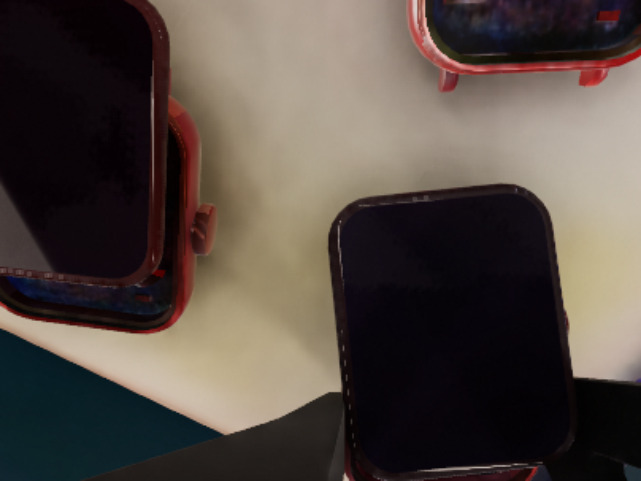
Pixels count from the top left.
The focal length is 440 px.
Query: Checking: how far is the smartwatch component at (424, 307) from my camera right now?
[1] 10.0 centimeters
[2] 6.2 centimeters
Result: 2
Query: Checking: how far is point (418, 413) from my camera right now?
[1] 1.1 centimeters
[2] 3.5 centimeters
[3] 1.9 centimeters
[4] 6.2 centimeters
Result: 4
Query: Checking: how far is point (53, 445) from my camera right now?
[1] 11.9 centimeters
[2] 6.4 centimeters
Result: 1
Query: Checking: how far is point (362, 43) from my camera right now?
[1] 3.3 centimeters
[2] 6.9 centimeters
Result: 2
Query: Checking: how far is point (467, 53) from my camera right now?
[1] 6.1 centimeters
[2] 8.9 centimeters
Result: 1
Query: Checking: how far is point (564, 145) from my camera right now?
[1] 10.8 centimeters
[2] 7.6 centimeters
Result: 2
